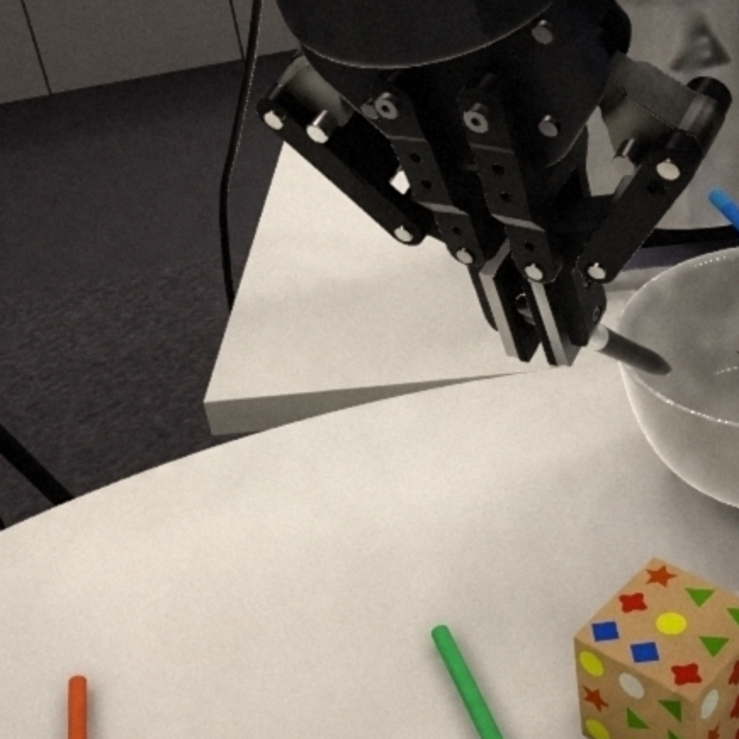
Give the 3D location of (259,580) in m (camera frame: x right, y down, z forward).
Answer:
(-0.052, 0.099, 0.635)

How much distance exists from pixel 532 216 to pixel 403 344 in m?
0.464

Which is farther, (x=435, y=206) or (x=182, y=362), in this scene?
(x=182, y=362)

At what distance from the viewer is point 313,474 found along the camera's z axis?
2.284ft

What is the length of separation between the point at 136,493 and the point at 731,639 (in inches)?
13.30

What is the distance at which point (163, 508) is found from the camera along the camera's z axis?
27.26 inches

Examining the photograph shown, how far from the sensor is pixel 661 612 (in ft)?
1.650

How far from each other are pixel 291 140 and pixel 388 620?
0.297 meters

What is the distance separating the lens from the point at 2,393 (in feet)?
7.309

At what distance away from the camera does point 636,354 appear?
447 millimetres

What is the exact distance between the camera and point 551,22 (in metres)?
0.286

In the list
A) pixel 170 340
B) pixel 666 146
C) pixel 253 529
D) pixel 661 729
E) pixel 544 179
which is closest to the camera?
pixel 666 146

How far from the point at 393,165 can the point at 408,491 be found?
32.7 cm

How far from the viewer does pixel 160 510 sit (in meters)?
0.692

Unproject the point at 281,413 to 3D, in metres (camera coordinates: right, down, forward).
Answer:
(-0.051, 0.026, 0.776)

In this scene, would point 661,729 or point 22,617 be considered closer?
point 661,729

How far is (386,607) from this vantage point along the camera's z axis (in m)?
0.607
